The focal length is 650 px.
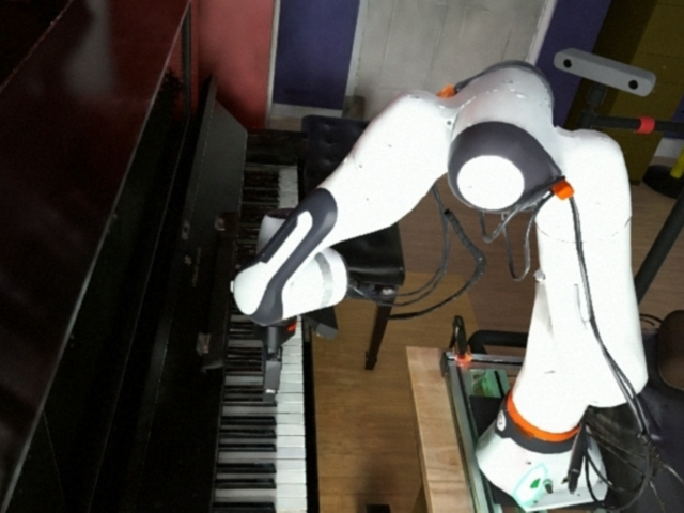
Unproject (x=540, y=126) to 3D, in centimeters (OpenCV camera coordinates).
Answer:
(21.2, -13.9, 69.3)

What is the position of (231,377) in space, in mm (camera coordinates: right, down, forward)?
(-209, 229, 1227)

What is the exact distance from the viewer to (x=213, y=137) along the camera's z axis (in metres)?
1.62

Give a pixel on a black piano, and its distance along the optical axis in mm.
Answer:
(174, 343), 1072 mm

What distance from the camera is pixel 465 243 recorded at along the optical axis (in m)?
0.98

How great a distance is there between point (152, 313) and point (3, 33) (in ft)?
1.53

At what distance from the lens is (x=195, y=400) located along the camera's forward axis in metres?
1.04

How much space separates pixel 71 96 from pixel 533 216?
0.59 metres

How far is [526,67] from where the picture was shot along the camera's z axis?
75.9cm

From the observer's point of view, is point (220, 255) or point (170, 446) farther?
point (220, 255)

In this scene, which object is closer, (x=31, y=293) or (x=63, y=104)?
(x=31, y=293)

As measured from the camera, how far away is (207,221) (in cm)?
137.6

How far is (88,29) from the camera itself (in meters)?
1.01

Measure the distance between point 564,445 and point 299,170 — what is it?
112.9cm

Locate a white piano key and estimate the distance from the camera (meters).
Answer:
(285,428), 1.152 meters

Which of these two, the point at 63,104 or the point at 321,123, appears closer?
the point at 63,104

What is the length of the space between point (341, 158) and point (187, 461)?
1644 mm

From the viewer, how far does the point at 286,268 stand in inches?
34.48

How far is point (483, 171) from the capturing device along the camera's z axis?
667 millimetres
